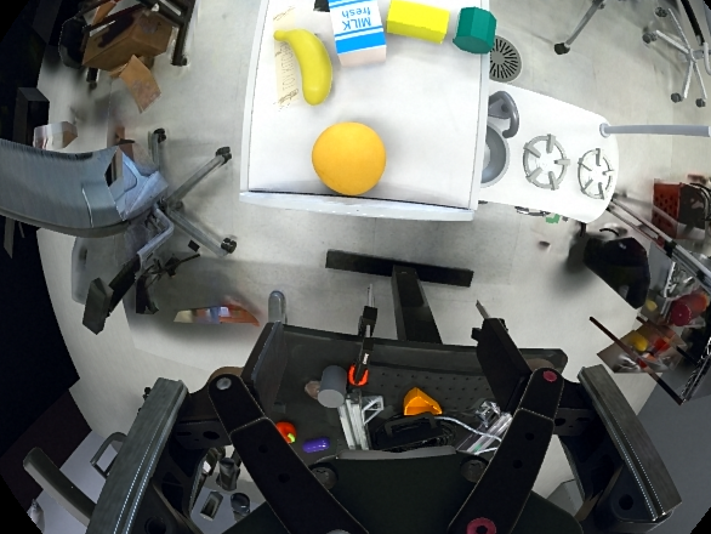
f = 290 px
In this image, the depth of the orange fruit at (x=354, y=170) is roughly twenty-three centimetres.
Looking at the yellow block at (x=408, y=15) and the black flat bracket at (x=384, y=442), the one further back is the black flat bracket.
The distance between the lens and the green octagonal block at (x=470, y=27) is nineteen centimetres.
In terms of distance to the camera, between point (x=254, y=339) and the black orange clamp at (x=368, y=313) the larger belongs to point (x=254, y=339).
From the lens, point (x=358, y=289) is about one hundred twenty-two centimetres away.
